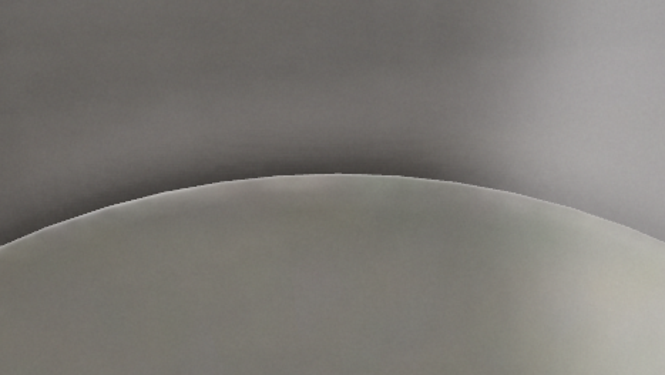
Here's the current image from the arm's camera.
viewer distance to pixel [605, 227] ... 0.080 m
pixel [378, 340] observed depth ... 0.075 m
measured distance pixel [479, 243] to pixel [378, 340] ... 0.008 m
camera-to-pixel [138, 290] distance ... 0.077 m
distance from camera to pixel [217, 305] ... 0.076 m
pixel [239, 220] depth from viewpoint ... 0.080 m
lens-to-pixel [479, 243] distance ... 0.079 m
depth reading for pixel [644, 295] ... 0.077 m
